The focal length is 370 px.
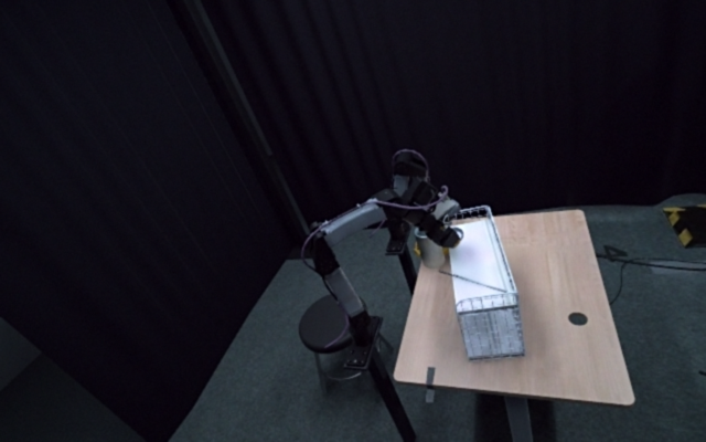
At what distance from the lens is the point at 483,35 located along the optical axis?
2.045 m

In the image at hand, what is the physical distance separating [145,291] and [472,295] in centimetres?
168.3

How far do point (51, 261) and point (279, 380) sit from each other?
1237 millimetres

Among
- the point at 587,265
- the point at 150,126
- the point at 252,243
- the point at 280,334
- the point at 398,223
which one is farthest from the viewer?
the point at 252,243

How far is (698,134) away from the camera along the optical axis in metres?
2.043

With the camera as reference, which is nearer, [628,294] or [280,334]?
[628,294]

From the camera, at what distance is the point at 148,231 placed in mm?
2004

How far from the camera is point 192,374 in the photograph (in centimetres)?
216.3

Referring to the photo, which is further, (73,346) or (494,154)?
(494,154)

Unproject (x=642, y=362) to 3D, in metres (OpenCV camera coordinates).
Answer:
(1.207, 0.591, 1.562)

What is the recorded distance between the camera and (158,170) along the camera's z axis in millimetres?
2121

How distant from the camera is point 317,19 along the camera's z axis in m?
2.207

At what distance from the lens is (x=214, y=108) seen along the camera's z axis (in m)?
2.501

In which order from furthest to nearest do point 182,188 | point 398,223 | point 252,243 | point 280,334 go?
1. point 252,243
2. point 280,334
3. point 182,188
4. point 398,223

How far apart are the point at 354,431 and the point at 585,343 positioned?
1.130 metres

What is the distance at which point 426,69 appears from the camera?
7.333ft

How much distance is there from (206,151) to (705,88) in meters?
2.796

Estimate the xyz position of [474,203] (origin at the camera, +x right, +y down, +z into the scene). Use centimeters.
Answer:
(86.8, -12.2, 266.6)

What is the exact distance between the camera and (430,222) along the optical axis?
109.8cm

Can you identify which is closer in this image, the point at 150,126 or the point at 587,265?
the point at 587,265

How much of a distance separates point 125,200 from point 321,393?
4.625 feet

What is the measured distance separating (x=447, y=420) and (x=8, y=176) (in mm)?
2061

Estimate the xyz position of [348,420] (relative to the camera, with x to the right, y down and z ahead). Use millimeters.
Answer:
(-24, 943, 1773)
